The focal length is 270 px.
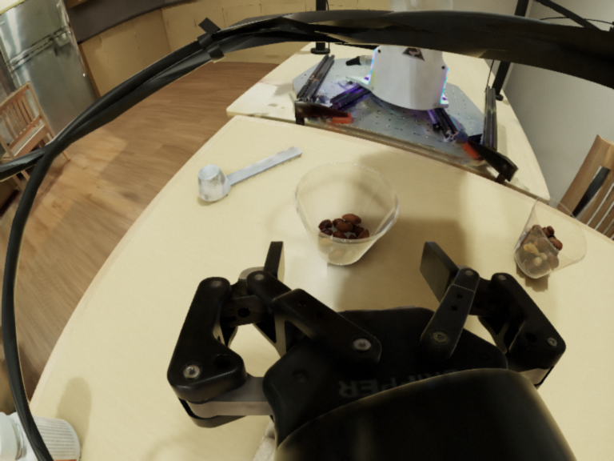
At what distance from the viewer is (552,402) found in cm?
14.9

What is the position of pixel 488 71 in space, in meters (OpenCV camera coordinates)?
(0.749, -0.656, 0.793)

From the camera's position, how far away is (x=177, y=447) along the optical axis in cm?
15.0

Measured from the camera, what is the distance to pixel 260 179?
1.061 ft

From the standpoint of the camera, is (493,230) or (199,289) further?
(493,230)

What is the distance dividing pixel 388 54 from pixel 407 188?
0.270 meters

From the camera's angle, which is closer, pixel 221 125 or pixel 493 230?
pixel 493 230

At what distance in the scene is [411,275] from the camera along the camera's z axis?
24.5 centimetres

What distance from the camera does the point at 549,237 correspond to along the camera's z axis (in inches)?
9.08

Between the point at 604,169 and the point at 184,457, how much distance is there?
1569mm

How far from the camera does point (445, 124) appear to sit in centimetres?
41.2

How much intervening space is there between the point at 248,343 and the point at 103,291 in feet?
0.584

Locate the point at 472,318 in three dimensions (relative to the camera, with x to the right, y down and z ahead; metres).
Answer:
(0.160, 0.085, 0.214)

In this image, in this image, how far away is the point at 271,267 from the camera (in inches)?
4.97

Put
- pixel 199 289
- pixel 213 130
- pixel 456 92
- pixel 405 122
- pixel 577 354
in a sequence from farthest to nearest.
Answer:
pixel 213 130 > pixel 456 92 > pixel 405 122 > pixel 577 354 > pixel 199 289

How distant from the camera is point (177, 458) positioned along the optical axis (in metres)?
0.144

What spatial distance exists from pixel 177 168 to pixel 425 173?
5.138 feet
